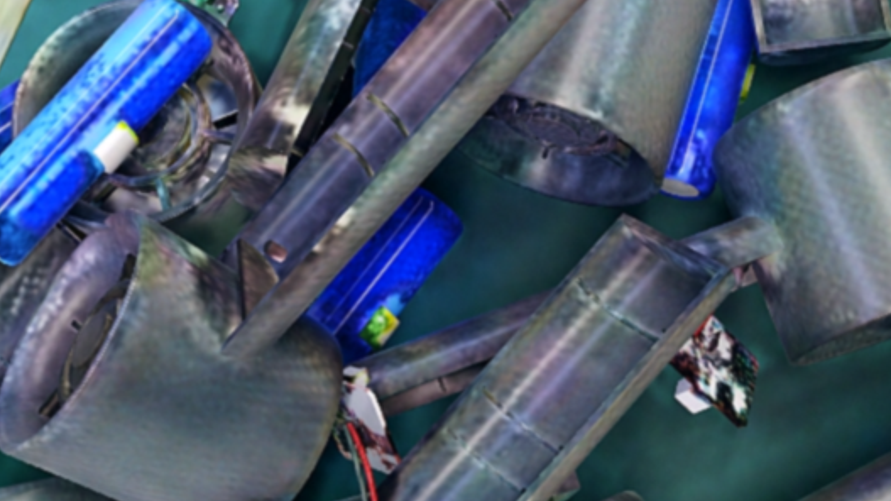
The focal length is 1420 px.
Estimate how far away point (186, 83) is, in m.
0.310
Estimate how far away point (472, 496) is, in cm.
28.9
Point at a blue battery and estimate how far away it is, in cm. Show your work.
Position in the image: (32, 183)
Edges: (52, 98), (121, 162)
Apparent size = sqrt((121 - 52)^2 + (162 - 98)^2) = 94 px
True size ≈ 1.9 cm
Depth = focal length * true size / apparent size = 1420 * 1.9 / 94 = 28.7 cm
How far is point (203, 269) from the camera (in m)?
0.278
